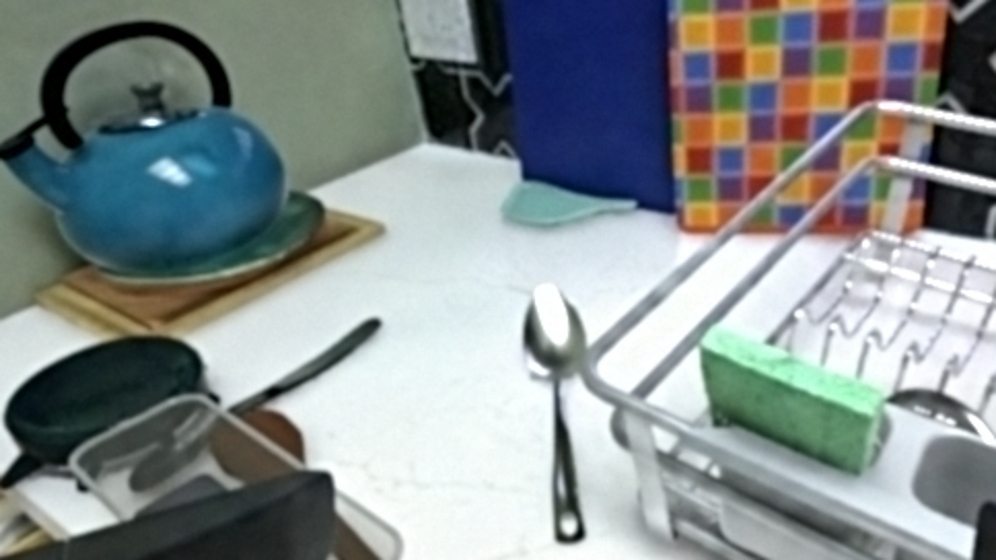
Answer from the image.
**Question:** camera image wise should i go up or down to be aiming at pixel 772,542
**Answer:** down

**Question:** Tell me the gap between the fingertips and the green sponge located at 768,394. Answer in m.
**Answer:** 0.190

**Question:** For alignment with the grey cutlery holder located at 939,503, what lateral step should the arm take in m?
**Answer:** right: 0.137

**Question:** What's the lateral misalignment of pixel 772,542 relative to the jaws in m?
**Answer:** right: 0.069

**Question:** In 3D, how far are the fingertips from pixel 568,501 in m?
**Answer:** 0.364

**Question:** Which way, and how far, should the hand shift sideways to be centered on pixel 698,480 in m?
**Answer:** right: 0.033

